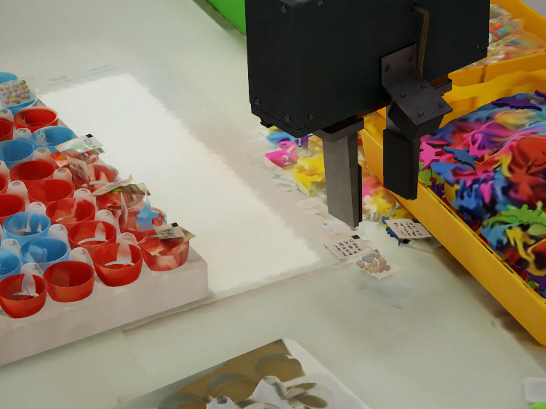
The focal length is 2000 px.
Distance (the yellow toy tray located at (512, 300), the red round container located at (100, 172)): 0.29 m.
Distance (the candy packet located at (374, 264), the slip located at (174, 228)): 0.13 m.
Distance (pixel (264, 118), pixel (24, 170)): 0.23 m.
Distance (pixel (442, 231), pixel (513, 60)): 0.14 m.
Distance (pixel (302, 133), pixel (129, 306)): 0.16 m.
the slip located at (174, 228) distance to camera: 1.21 m.
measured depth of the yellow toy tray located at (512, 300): 1.19 m.
